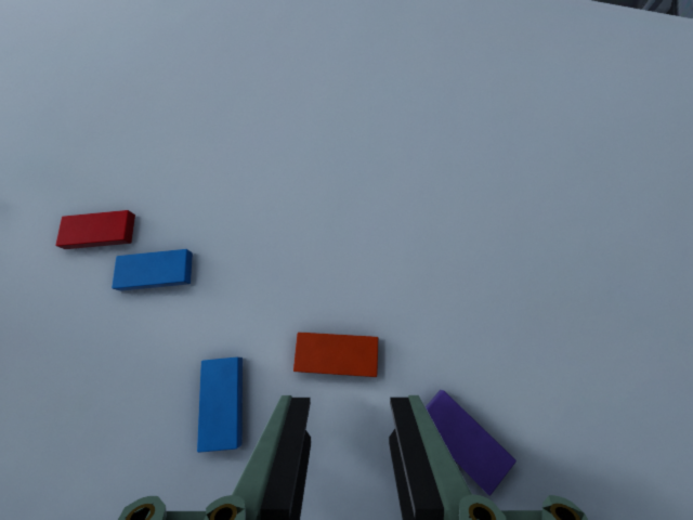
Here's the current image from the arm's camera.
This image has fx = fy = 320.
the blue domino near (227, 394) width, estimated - 2.2 centimeters
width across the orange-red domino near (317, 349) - 2.0 centimeters
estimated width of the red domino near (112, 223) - 2.2 centimeters
